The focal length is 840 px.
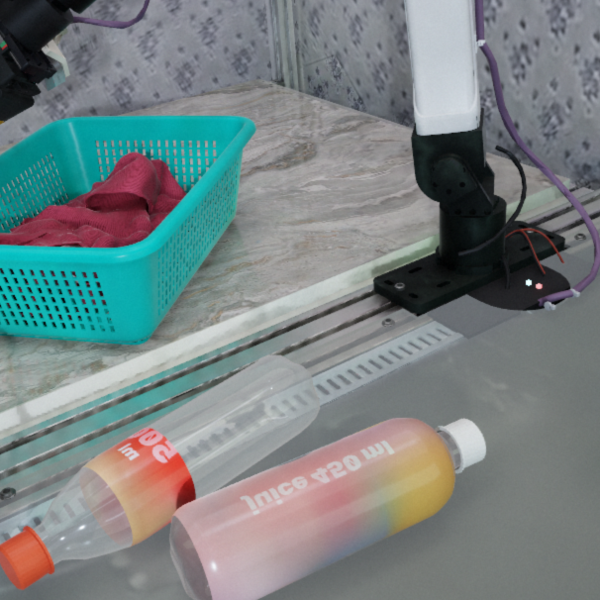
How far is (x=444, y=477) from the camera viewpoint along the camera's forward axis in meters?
0.51

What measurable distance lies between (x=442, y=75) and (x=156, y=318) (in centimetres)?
32.9

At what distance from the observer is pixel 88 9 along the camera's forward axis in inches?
51.86

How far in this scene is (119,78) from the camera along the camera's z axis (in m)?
1.39

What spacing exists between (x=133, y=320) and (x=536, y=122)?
653 millimetres

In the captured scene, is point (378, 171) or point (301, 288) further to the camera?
point (378, 171)

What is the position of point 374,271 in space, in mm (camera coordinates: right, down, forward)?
(78, -29, 881)

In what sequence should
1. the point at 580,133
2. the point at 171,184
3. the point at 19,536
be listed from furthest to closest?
the point at 580,133 > the point at 171,184 > the point at 19,536

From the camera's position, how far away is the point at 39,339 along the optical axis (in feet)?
2.58

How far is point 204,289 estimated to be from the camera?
84.5 centimetres

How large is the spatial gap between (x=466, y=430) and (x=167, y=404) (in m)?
0.26

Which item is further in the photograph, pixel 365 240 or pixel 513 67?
pixel 513 67

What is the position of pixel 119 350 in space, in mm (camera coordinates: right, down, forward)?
(-163, 45, 757)

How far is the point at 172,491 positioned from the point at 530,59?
0.81 m

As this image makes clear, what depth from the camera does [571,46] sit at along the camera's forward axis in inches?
40.97

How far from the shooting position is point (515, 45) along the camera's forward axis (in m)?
1.11

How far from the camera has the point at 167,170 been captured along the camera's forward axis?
0.99 meters
